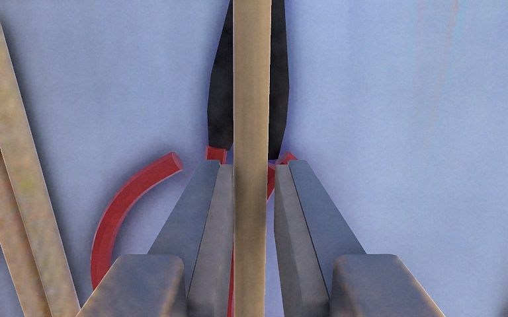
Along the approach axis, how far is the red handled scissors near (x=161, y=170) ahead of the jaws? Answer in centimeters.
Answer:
Still 3.2 centimeters.
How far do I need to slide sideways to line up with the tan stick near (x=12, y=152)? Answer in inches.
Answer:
Roughly 3.0 inches left.
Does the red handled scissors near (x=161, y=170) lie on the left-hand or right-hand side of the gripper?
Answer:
For the red handled scissors near (x=161, y=170), it's left.
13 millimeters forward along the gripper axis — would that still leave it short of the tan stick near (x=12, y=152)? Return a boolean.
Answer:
True
